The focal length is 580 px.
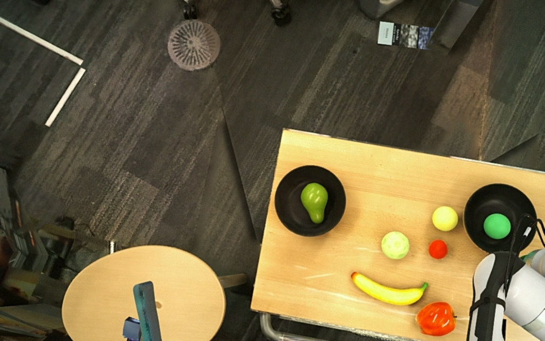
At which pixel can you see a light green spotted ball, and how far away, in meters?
(396,250), 1.353 meters

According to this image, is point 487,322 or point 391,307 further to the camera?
point 391,307

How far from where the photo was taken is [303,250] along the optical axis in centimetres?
141.9

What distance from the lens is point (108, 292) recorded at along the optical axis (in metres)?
1.51

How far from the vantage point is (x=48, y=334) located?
68.70 inches

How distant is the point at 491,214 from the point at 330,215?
383 millimetres

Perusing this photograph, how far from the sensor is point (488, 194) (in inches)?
55.86

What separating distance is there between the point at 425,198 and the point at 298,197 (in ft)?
1.03

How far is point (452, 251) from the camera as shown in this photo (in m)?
1.41

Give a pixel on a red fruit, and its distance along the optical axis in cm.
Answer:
(436,248), 136.3 cm

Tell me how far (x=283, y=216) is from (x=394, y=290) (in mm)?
312

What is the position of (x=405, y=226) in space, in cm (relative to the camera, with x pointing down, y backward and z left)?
(13.8, -142.6, -32.6)

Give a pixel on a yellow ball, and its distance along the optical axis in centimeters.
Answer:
(448, 216), 137.1 centimeters

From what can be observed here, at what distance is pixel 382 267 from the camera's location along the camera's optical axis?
140.8cm

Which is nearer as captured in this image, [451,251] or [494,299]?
[494,299]

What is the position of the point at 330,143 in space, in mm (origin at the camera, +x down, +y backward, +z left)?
(-69, -1469, -147)

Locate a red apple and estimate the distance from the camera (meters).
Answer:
[430, 320], 1.320 meters

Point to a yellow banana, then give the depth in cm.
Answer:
(378,293), 135.9 cm

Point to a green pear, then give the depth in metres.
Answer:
[311, 193], 1.378 metres

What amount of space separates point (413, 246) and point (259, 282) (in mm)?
384

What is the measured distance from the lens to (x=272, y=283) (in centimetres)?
140.5

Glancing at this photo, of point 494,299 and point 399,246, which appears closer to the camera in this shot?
point 494,299

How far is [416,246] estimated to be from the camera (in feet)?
4.65
